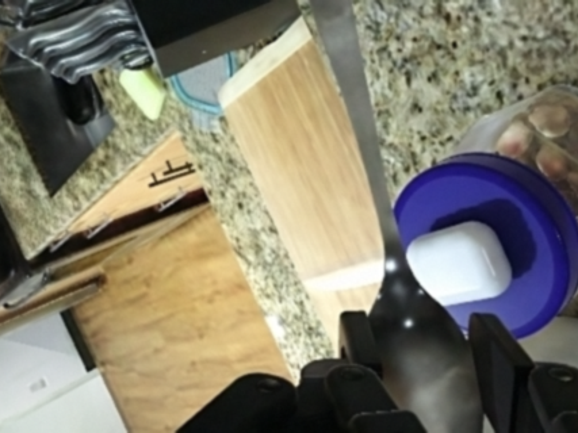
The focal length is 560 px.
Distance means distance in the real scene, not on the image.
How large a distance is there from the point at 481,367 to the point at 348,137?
0.580m

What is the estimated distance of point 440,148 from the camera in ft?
1.708

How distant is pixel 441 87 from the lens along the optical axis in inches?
19.68

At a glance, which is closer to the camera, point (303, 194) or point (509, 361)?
point (509, 361)

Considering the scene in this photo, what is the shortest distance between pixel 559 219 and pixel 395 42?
0.279m

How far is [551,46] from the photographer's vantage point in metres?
0.426

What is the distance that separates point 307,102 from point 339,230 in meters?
0.180

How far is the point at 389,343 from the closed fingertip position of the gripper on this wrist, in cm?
0.8

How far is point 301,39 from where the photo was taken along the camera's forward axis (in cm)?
71.7

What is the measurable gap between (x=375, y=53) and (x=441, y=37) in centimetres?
7.2

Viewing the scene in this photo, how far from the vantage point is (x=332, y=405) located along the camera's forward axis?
115 millimetres

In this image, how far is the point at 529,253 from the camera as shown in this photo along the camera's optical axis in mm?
305

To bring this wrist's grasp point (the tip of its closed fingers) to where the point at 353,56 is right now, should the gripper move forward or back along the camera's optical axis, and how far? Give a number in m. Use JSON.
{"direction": "forward", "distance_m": 0.027}

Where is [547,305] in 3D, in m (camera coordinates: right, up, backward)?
(0.142, -0.049, -0.307)

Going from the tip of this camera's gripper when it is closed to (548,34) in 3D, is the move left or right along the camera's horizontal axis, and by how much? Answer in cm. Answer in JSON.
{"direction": "right", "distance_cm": 15.9}

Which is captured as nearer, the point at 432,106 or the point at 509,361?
the point at 509,361

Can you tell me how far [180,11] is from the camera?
61.2 cm

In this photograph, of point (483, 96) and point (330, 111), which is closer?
point (483, 96)

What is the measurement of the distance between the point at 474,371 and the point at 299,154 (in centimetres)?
64.2

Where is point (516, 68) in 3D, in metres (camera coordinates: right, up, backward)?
(0.182, 0.119, -0.449)

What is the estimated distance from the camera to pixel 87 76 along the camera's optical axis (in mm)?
1539

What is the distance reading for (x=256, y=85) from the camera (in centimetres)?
80.2

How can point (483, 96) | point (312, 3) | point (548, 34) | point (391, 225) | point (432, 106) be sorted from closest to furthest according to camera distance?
point (391, 225), point (312, 3), point (548, 34), point (483, 96), point (432, 106)

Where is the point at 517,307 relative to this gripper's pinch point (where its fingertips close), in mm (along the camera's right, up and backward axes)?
(93, -15, -152)

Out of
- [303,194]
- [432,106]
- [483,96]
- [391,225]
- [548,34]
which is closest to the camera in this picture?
[391,225]

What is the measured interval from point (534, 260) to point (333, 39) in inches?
7.05

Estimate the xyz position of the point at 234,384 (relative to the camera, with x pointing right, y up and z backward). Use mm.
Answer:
(-11, -35, -116)
